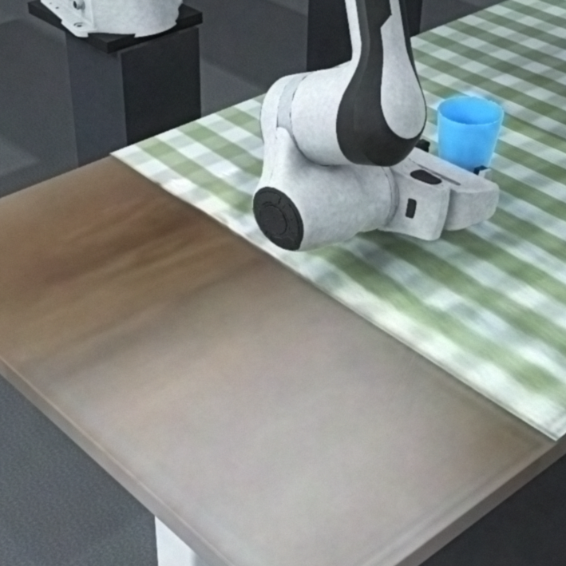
Distance of the surface at 279,551 from camera < 80 inches?
A: No
B: Yes
Answer: B: Yes
How far off is the surface at 279,551 from the surface at 89,449?
A: 18.7 inches
B: 3.9 inches
C: 1.8 inches
D: 8.5 inches
Answer: D: 8.5 inches
Taking depth into account, what's the distance between the surface at 230,560 and the surface at 528,173?
A: 28.3 inches
B: 57.5 inches
C: 13.9 inches
Answer: A: 28.3 inches
farther from camera: the surface at 81,212 than the surface at 458,424?
A: No
B: Yes
Answer: B: Yes
Give me the direct distance from the surface at 81,212 to the surface at 458,424.
A: 10.3 inches
B: 21.1 inches
Answer: B: 21.1 inches
